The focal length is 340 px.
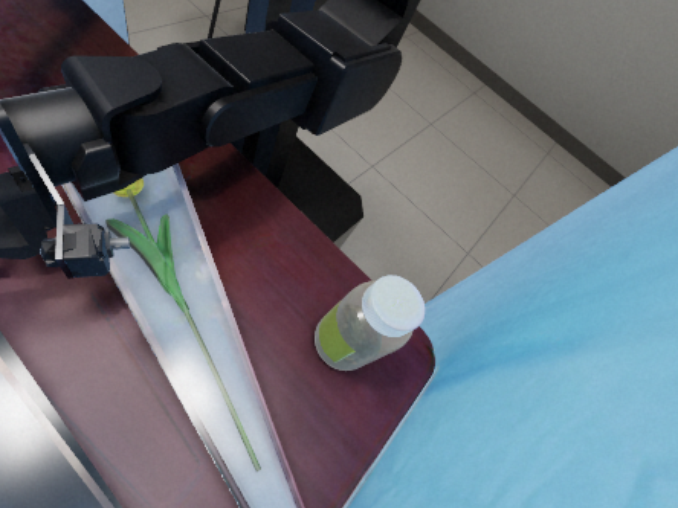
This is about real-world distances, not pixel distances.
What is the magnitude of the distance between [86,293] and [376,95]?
0.420m

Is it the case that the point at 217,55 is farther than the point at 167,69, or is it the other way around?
the point at 217,55

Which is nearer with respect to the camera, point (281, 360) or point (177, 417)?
point (177, 417)

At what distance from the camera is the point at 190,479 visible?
0.237 metres

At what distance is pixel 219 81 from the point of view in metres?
0.270

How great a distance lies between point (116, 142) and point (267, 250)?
0.178 metres

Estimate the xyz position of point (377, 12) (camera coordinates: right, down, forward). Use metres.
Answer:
(0.039, -0.281, 0.439)

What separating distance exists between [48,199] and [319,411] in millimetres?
278

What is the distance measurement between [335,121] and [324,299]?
0.214 meters

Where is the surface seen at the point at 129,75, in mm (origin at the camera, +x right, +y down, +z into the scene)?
(-146, -121, 224)

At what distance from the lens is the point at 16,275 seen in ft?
0.843

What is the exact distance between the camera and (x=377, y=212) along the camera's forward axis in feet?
5.101

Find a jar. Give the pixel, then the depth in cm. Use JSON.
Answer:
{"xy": [333, 334], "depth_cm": 29.1}

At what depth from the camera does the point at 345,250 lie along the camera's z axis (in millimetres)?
1376

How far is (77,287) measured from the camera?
272 mm

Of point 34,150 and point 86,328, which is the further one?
point 86,328

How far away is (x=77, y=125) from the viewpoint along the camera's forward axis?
20.4 cm

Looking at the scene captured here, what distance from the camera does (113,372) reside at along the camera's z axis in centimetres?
25.1
